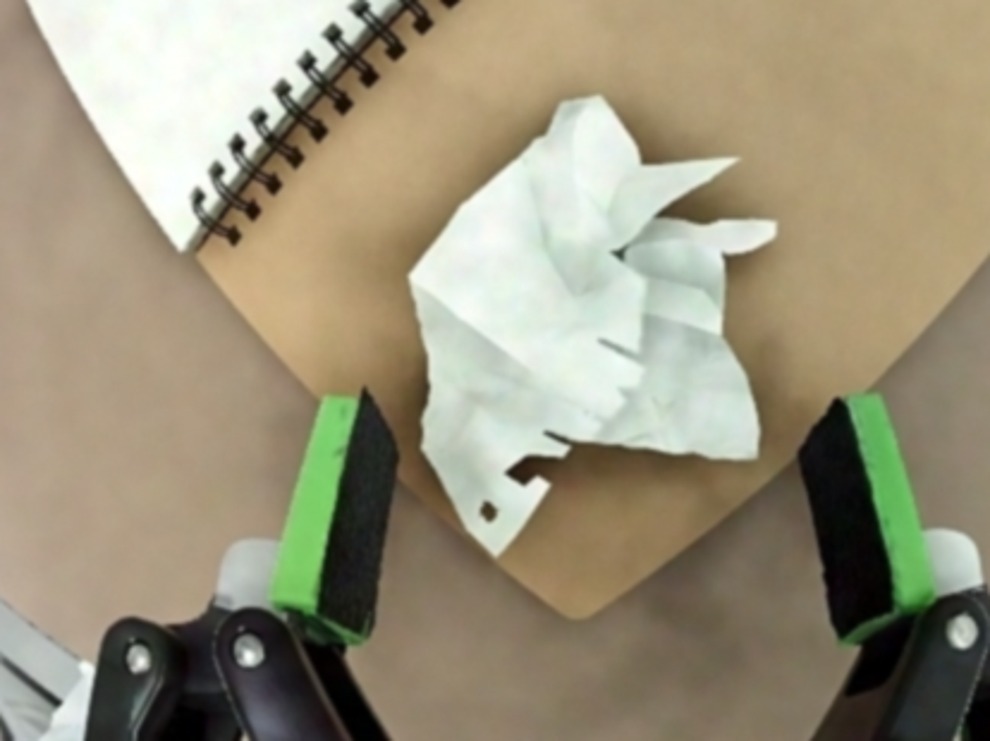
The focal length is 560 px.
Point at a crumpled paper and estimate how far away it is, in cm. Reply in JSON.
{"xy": [503, 314], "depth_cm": 8.5}
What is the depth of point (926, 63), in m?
0.111
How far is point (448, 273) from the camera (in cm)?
8.7
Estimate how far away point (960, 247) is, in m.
0.119
